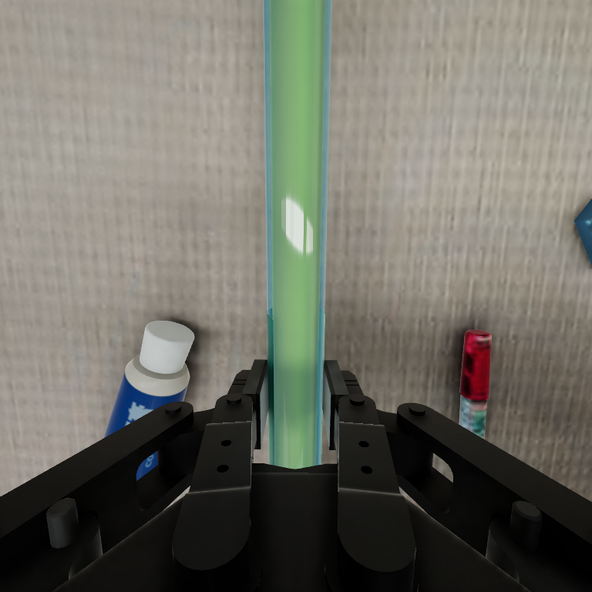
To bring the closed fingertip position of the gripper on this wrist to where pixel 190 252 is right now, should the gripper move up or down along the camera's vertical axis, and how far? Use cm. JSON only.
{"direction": "up", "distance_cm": 6.9}

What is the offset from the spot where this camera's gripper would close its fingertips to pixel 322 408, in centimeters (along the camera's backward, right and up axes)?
(0.0, 1.2, -1.1)

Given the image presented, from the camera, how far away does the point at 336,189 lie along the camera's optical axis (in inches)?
8.04

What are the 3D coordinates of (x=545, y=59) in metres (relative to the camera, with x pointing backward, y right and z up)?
(-0.191, 0.145, 0.138)

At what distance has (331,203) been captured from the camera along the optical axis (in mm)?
206

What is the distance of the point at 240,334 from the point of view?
22.1cm

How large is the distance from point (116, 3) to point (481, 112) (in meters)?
0.22

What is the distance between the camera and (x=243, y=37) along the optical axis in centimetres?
19.0

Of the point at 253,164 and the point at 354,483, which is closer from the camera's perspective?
the point at 354,483

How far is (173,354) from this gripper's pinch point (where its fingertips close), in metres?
0.08

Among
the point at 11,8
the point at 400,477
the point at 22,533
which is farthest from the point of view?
the point at 11,8

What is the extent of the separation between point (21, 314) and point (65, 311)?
30 mm

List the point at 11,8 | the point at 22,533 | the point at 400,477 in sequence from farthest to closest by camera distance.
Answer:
the point at 11,8, the point at 400,477, the point at 22,533

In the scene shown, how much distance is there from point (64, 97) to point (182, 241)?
0.11 m

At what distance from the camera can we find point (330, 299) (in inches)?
8.52

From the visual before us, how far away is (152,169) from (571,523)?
0.766 ft

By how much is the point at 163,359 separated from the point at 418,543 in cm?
16.4

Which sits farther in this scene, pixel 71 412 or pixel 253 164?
pixel 71 412

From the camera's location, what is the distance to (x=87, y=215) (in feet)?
0.68

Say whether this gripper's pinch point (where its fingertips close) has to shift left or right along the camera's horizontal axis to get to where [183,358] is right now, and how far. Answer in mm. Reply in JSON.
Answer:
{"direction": "left", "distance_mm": 68}

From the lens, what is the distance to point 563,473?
23.8 cm

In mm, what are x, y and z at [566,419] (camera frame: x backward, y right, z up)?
(-231, 191, -87)

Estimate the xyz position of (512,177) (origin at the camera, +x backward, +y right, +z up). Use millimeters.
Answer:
(-203, 134, 73)

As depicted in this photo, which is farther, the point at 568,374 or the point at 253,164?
the point at 568,374

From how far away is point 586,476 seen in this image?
23.8 centimetres

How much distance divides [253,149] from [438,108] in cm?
11.3

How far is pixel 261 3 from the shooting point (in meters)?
0.19
